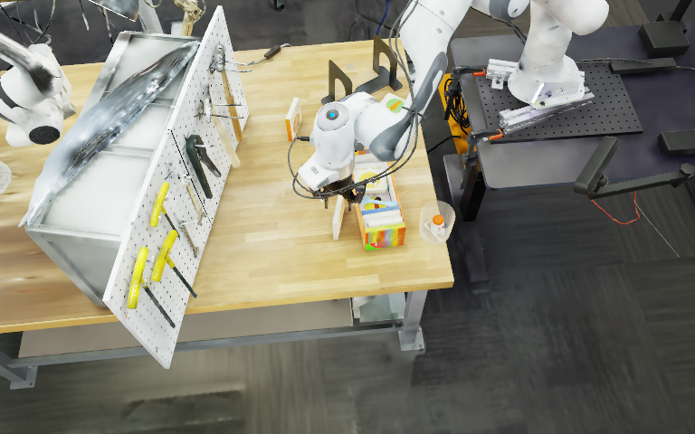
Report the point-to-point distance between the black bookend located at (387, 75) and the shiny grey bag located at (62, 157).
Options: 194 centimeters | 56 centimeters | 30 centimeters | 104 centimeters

104 centimeters

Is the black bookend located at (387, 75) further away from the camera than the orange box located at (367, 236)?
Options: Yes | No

Yes

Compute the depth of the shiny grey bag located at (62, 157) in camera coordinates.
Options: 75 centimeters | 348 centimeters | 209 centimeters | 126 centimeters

126 centimeters

